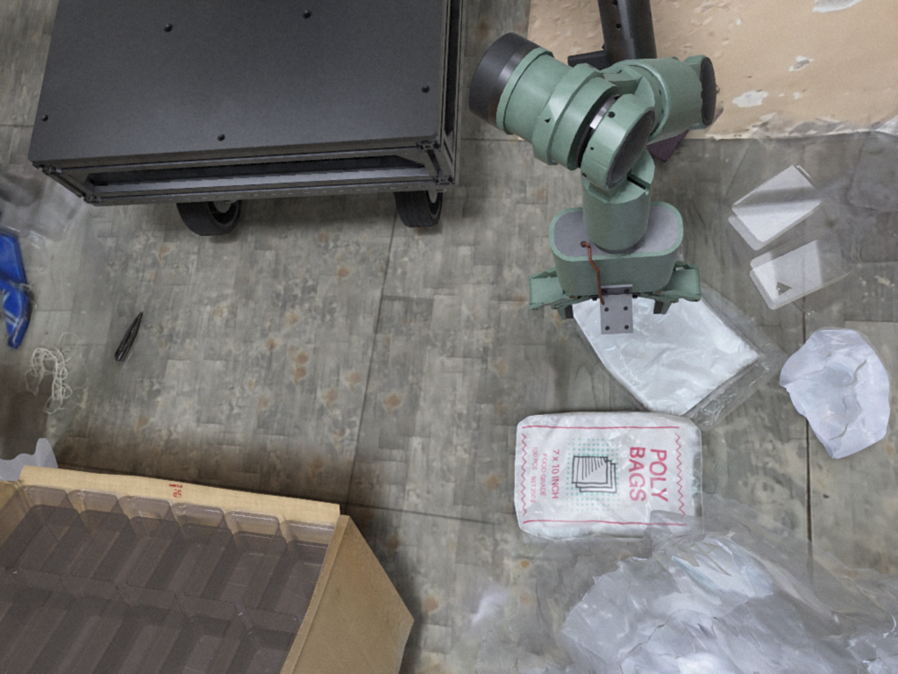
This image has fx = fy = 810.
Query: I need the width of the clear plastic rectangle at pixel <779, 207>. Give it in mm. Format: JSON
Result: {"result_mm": 76}
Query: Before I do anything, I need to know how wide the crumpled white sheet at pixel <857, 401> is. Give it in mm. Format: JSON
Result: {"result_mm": 122}
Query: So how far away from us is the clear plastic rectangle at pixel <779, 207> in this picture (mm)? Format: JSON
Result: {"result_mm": 1147}
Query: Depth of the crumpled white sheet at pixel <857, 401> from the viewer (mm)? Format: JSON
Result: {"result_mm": 990}
